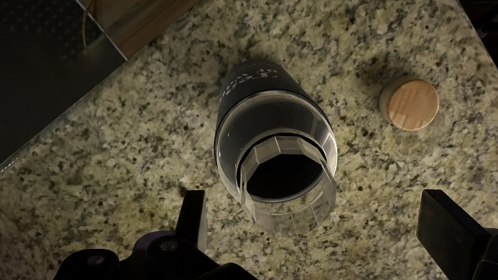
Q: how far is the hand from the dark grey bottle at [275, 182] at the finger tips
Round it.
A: approx. 11 cm
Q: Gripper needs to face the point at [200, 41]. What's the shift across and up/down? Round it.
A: left 6 cm / up 5 cm
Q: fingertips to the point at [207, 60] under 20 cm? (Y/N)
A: N
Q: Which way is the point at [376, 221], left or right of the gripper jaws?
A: right
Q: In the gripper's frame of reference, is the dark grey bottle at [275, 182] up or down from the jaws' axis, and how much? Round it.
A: down 4 cm
